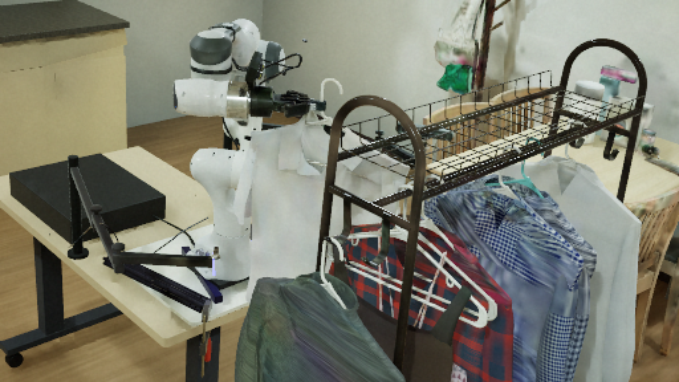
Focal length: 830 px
[request] Let me know the depth of the clothes rack at <413, 228>.
1) 5 feet 2) 2 feet
[reply] 1
[request] I'd like the distance from the camera to the spot at <605, 232>.
1) 12 feet 2) 7 feet
[reply] 2
[request] What is the distance between the camera and the spot at <275, 329>?
1) 6 feet 2) 3 feet
[reply] 1
[request] How far does the camera sit from the spot at <444, 224>?
1) 5 feet 2) 7 feet
[reply] 2
[request] Which of the spot at <375, 269> and the spot at <96, 194> is the camera farther from?
1) the spot at <96, 194> 2) the spot at <375, 269>
[reply] 1
[request] What depth would a depth sensor at the camera report for the spot at <572, 190>?
1) 12 feet 2) 7 feet 3) 34 feet 4) 20 feet
[reply] 2
[request] Estimate the distance between the camera and the spot at <360, 251>.
1) 13 feet 2) 3 feet 3) 6 feet 4) 1 foot
[reply] 3
[request] Let me check the distance from the spot at <605, 232> to the spot at <360, 251>.
1) 6 feet 2) 2 feet 3) 3 feet
[reply] 2
